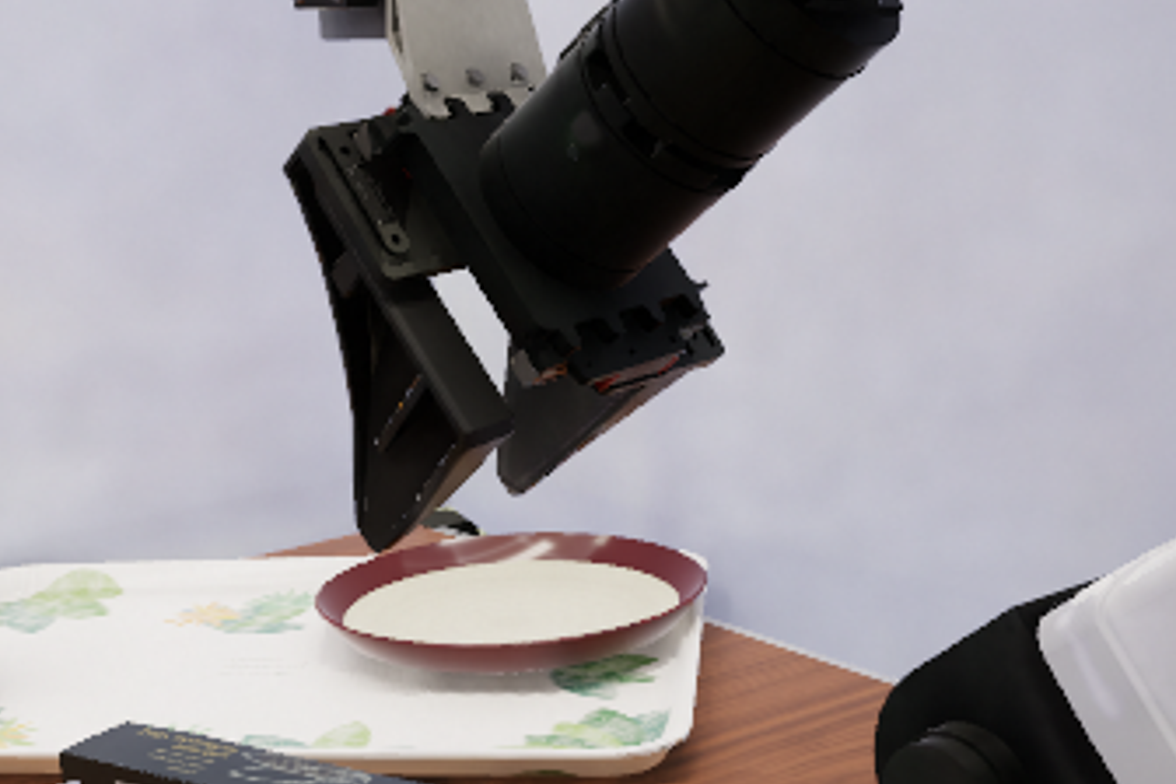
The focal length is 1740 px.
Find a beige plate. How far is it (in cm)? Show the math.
Pixel: (463, 614)
Edges: (315, 602), (692, 602)
Span in pixels = 692 − 315 = 377 px
Physical span ≈ 19.8 cm
Depth = focal length × physical span ÷ span in pixels = 1740 × 19.8 ÷ 377 = 91.4 cm
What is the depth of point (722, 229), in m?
0.919
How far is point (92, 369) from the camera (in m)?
1.091
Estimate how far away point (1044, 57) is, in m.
0.728
